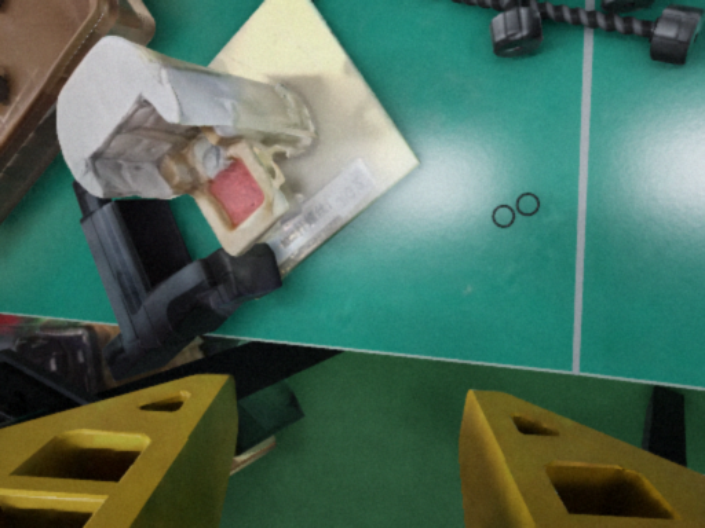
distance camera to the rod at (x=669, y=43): 11.6 inches
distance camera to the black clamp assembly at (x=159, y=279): 16.8 inches
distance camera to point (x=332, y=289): 16.3 inches
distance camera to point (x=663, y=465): 2.9 inches
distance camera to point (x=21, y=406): 21.5 inches
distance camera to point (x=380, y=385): 48.3 inches
